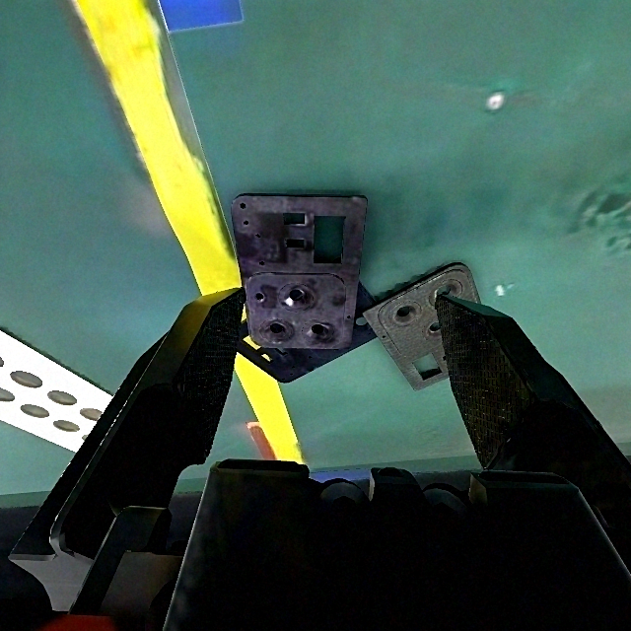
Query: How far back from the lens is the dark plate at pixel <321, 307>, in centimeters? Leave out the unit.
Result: 14.0
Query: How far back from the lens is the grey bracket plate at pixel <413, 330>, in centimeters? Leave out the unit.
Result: 15.4
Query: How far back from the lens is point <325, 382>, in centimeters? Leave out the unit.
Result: 18.9
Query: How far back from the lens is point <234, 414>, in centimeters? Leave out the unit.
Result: 20.8
